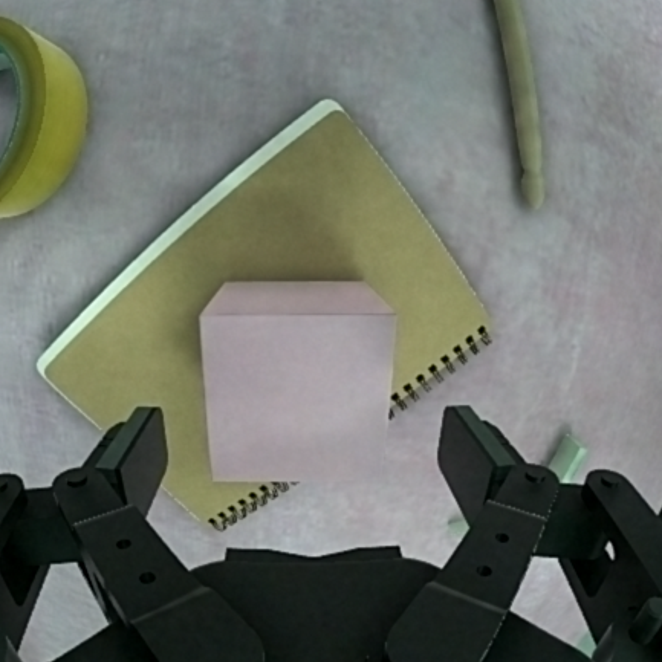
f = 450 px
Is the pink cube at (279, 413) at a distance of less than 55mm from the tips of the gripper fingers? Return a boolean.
true
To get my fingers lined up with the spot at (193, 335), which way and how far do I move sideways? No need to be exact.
5cm to the left
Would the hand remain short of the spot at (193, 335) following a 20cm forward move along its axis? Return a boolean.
false
